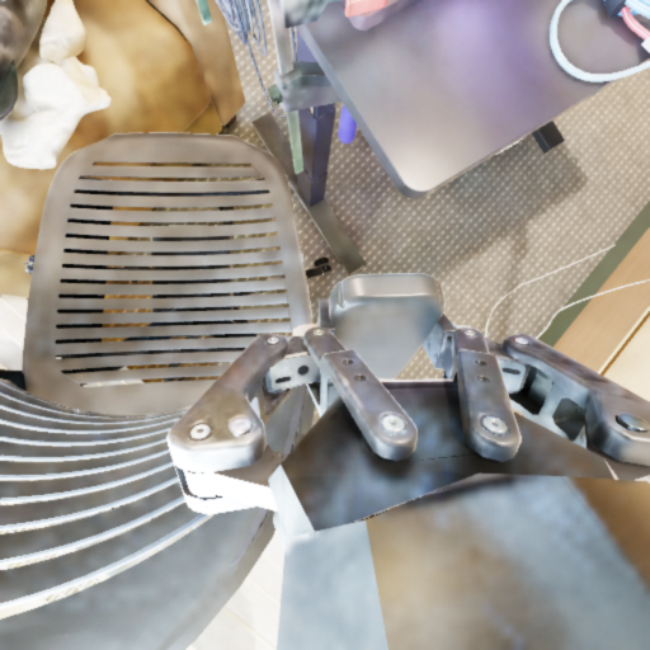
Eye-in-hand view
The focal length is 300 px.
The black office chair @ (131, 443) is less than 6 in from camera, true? Nope
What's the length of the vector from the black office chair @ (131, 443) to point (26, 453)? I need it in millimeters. 90 mm
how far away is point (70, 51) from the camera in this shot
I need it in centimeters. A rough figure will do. 51 cm
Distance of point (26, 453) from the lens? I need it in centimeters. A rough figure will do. 27 cm
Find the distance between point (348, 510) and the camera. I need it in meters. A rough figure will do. 0.06 m
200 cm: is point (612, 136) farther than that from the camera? Nope
